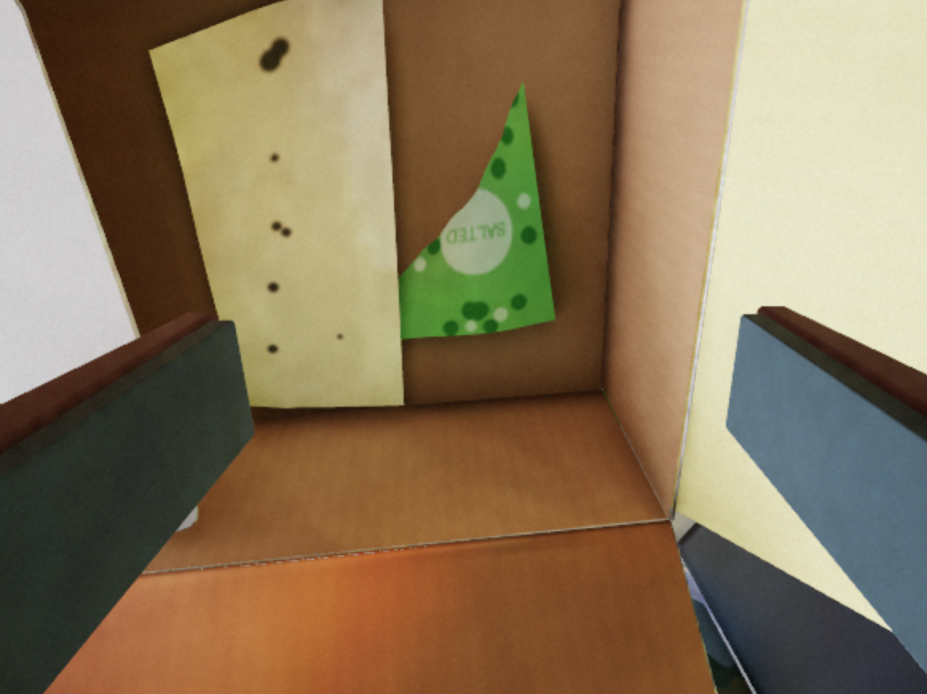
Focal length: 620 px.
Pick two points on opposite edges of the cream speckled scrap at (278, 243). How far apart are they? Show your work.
Physical span ≈ 17.6 cm
Endpoints: (265, 6), (288, 408)
Apparent span = √((288 - 265)² + (408 - 6)²) = 403 px
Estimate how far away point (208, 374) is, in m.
0.085
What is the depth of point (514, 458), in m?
0.303
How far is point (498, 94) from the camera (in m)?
0.272
